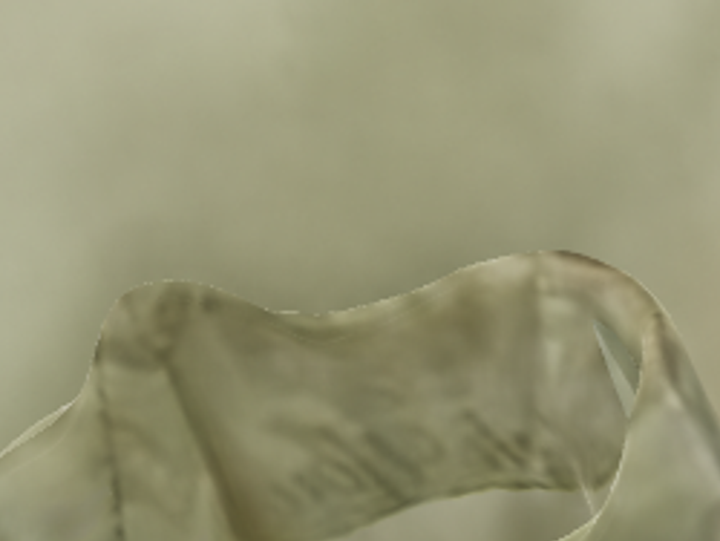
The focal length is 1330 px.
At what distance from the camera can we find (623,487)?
1.338 feet

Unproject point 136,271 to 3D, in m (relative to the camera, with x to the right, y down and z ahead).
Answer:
(-0.096, 0.001, 0.590)

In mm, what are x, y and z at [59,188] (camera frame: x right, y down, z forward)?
(-123, -33, 562)

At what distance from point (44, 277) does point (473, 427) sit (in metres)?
0.193

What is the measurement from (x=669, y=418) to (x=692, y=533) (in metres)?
0.038

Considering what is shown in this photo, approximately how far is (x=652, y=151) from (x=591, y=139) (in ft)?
0.116

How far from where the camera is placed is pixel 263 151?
581 millimetres

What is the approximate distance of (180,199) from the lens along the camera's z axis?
580 mm

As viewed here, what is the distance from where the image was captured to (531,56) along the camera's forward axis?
1.966 ft

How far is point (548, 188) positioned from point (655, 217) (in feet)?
0.215

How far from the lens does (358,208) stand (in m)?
0.608

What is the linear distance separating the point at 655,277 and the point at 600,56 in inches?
5.15

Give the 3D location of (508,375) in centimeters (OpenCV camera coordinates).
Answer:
(6.2, 4.4, 54.8)

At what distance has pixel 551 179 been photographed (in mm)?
633

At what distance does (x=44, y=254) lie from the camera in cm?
57.3

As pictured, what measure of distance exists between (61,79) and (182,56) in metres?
0.048

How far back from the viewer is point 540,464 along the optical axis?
560mm

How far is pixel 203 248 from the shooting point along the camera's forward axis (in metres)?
0.594
